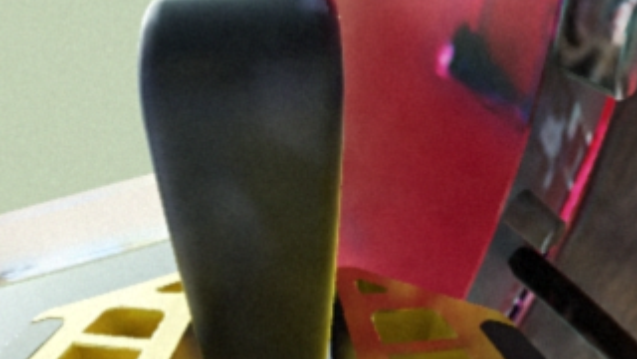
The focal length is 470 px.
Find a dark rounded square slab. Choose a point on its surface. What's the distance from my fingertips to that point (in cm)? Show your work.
Where the fingertips would meet: pixel (272, 285), depth ≈ 9.4 cm
Dark rounded square slab: pixel (261, 94), depth ≈ 4.3 cm
Forward = object depth - fingertip depth = 4.3 - 9.4 = -5.1 cm
Right of the fingertips ≈ -0.3 cm
Down from the fingertips ≈ -3.3 cm
Straight-line distance = √(forward² + right² + down²) = √((-5.1)² + (-0.3)² + (-3.3)²) = 6.1 cm
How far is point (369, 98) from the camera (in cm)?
12.8
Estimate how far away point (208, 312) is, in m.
0.062
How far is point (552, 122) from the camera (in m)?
0.087
